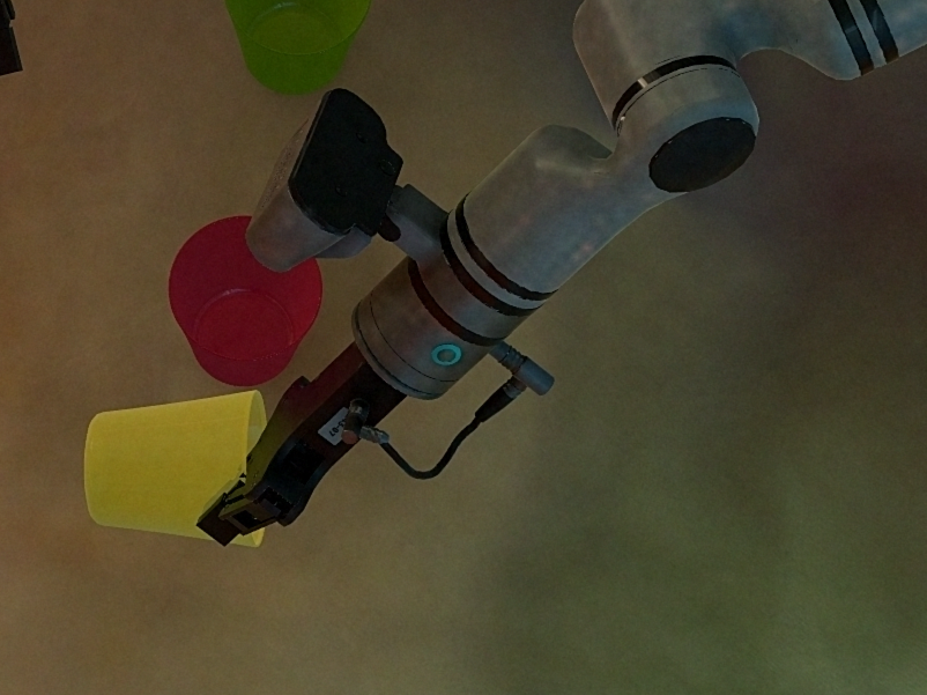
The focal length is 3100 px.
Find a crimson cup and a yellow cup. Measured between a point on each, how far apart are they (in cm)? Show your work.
Crimson cup: at (242, 330), depth ≈ 160.1 cm
Yellow cup: at (133, 448), depth ≈ 147.4 cm
Gap across the image ≈ 7.6 cm
Depth gap = 160.1 - 147.4 = 12.7 cm
Distance = √(gap across the image² + depth gap²) = √(7.6² + 12.7²) = 14.8 cm
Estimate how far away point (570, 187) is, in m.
1.296
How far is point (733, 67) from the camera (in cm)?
127.7
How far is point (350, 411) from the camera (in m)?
1.380
